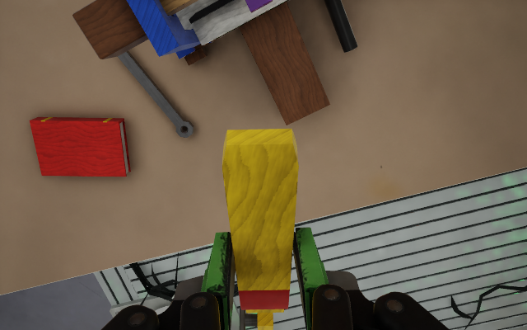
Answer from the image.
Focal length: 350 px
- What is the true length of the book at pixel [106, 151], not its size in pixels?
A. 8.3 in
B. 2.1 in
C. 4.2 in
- C
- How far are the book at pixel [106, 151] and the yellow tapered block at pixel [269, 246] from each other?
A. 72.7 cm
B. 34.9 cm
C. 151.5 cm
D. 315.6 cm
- B
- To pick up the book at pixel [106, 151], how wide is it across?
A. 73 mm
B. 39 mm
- A
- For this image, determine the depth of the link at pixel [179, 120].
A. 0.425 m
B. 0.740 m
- A
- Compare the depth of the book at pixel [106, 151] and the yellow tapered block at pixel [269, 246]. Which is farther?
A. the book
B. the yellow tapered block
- A
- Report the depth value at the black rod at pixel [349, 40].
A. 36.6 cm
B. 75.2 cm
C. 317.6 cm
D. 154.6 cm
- A
